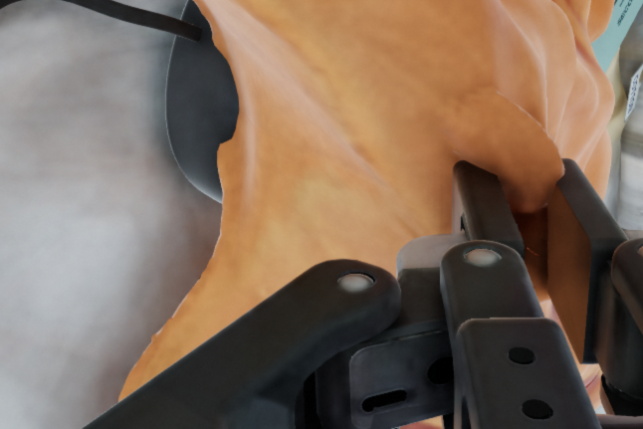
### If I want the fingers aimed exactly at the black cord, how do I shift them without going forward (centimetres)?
left: 10 cm / up: 2 cm

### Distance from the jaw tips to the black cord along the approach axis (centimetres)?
about 8 cm

